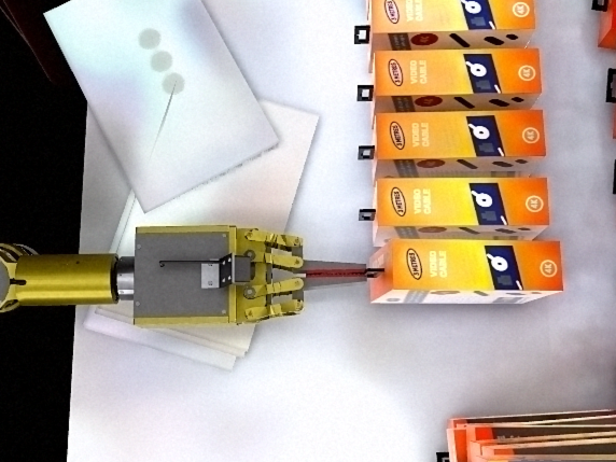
Pixel (492, 461) lies at roughly 48.6 centimeters from the camera.
In this image, the depth of the white rectangular panel near (195, 122) is roughly 87.9 centimeters.
From the camera's viewpoint, the farther of pixel (224, 185) and pixel (397, 278) is pixel (224, 185).
In this image, the depth of the orange box near (497, 269) is roughly 73.5 centimeters.
